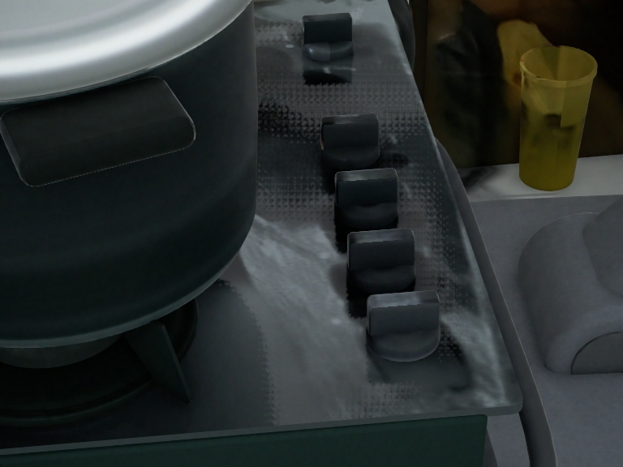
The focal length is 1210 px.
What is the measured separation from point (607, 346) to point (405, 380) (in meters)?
0.788

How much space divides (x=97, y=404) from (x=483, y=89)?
1.594 meters

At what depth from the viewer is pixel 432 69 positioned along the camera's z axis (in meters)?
2.056

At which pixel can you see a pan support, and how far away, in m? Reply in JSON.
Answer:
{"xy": [157, 357], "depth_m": 0.580}

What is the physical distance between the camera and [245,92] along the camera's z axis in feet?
1.817

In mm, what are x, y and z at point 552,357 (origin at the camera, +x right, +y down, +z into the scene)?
(269, 138, 1346)

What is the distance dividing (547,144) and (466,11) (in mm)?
263

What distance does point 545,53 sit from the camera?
6.750 ft

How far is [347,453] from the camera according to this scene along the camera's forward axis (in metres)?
0.584

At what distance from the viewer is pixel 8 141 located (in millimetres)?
450

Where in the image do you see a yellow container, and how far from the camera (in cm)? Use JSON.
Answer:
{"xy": [542, 102], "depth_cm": 199.4}

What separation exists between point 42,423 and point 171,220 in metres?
0.122

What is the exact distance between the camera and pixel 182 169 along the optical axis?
0.526 m

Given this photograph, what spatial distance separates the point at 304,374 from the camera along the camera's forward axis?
60.0 cm

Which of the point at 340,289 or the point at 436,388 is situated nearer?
the point at 436,388

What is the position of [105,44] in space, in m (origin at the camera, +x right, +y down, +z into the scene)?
(-0.082, -0.075, 0.478)

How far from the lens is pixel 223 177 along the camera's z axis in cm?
55.4

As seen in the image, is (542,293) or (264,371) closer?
(264,371)
